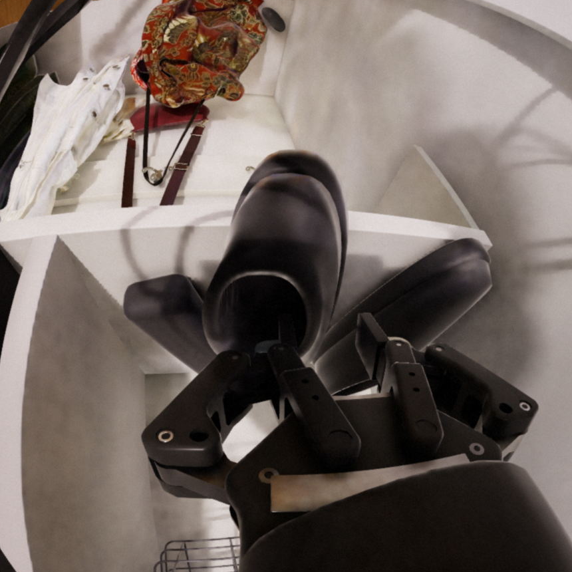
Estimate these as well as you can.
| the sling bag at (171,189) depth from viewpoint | 52.9 cm. |
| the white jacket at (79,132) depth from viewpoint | 46.1 cm. |
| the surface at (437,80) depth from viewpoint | 26.6 cm. |
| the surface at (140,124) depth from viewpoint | 66.7 cm. |
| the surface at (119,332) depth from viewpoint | 26.3 cm. |
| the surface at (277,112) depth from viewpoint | 89.8 cm. |
